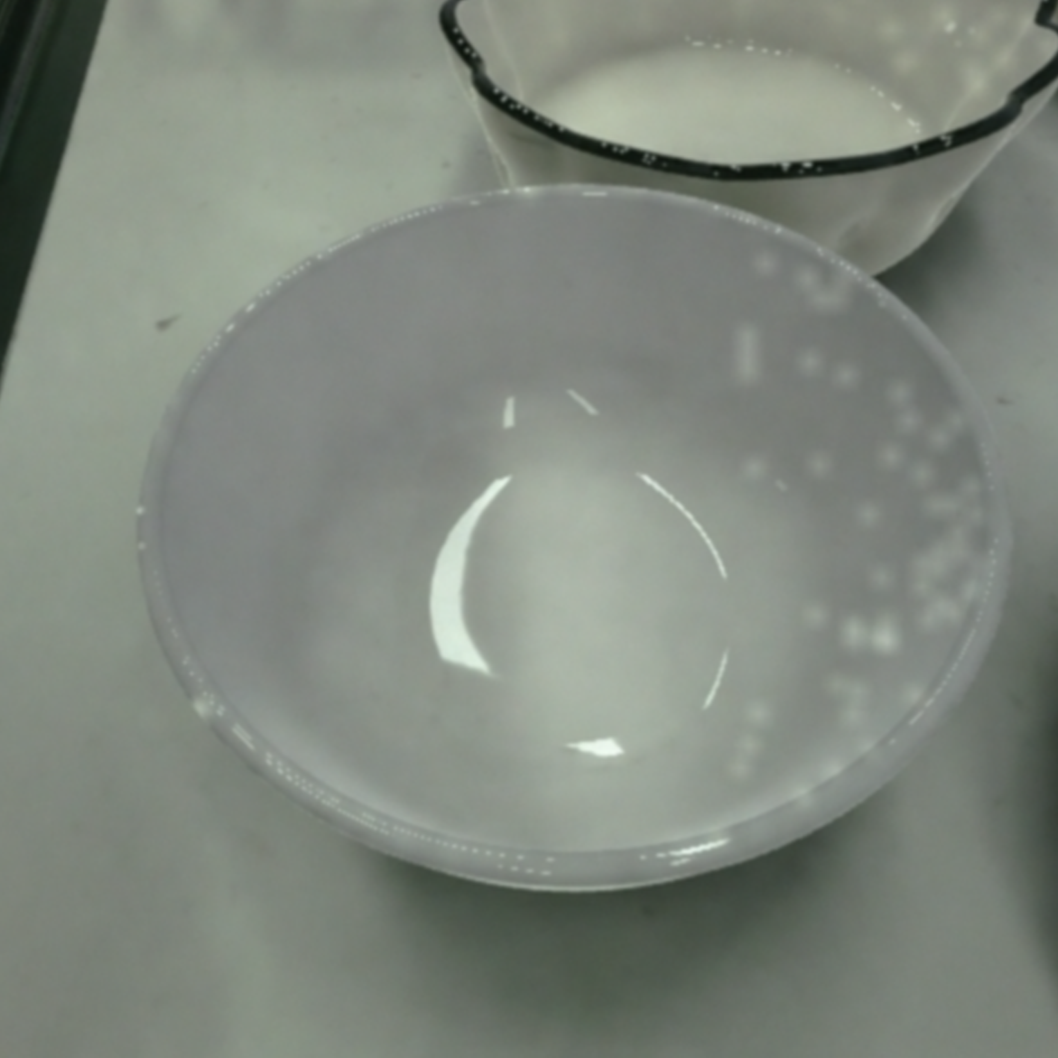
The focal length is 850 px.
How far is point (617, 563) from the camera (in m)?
0.155
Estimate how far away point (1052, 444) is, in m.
0.177
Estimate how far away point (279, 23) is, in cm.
29.7
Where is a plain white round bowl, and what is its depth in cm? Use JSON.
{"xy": [702, 460], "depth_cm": 15.9}
